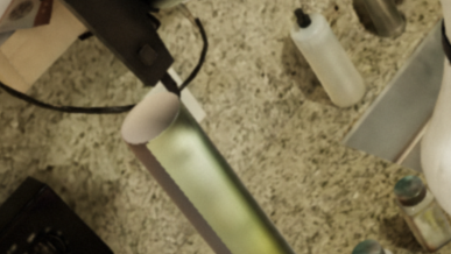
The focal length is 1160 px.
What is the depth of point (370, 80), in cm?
201.2
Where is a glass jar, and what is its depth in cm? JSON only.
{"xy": [435, 223], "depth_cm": 164.0}
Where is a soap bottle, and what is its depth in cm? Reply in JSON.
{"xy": [318, 43], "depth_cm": 189.4}
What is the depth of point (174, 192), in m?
0.472
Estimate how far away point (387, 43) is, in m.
2.062
